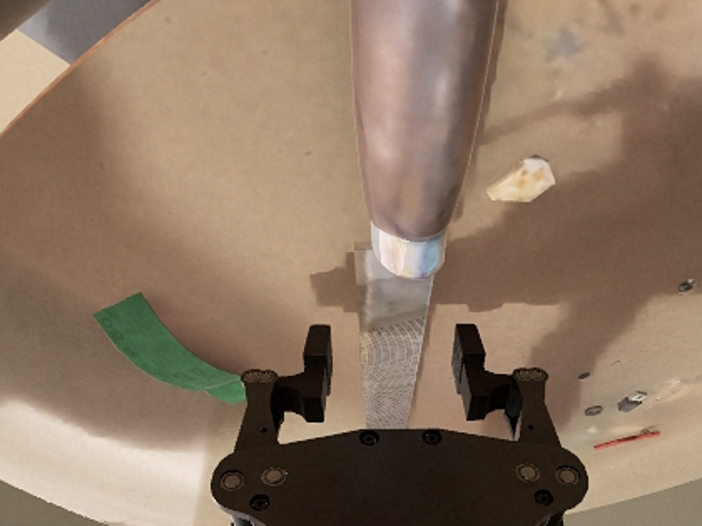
Operator: What distance separates point 289,394 from the camera?
Robot: 14.9cm
Operator: So how far is the green sandpaper strip located at 136,321 from point 289,394?
Robot: 9.3cm
Operator: I'd like the distance from the camera to the green sandpaper strip located at 136,321.
Robot: 20.3cm
Operator: From point 547,434, how far is point 301,495?
Robot: 6.6cm
Operator: Tell me which of point 547,434 and point 529,518 is more distant from the lens.
Robot: Point 547,434
Operator: Which one is closer to the lens, point 423,456 or point 515,408, in this image?
Robot: Point 423,456
